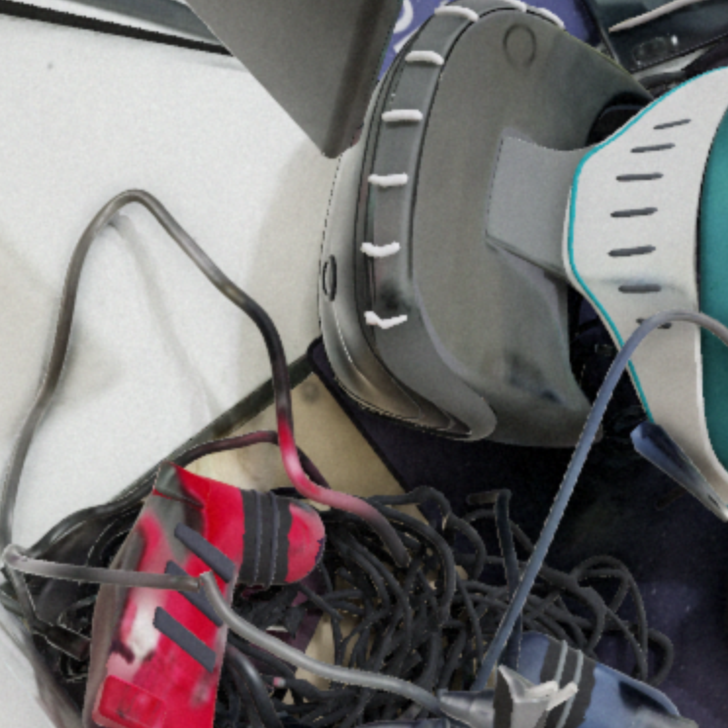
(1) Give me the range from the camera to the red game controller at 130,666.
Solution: Approx. 45.3 centimetres.
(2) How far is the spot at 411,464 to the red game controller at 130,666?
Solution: Approx. 18.9 centimetres.
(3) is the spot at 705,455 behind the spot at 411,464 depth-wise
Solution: No.
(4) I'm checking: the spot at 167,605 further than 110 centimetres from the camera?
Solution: No.
